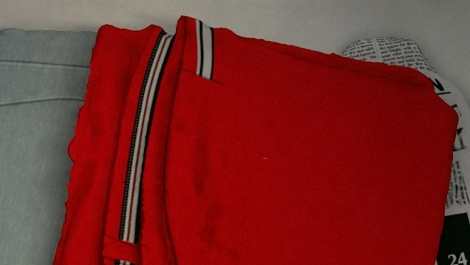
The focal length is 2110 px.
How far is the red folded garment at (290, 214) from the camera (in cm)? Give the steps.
Actual size ~ 29.7 cm
Edge pixels: (69, 175), (439, 241)
Size in pixels = sqrt((439 - 69)**2 + (241 - 175)**2) = 376 px
Distance from the camera = focal length * actual size / size in pixels = 2110 * 29.7 / 376 = 166.7 cm
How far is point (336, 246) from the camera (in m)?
1.66
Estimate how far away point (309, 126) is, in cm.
168.0
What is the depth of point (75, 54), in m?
1.73
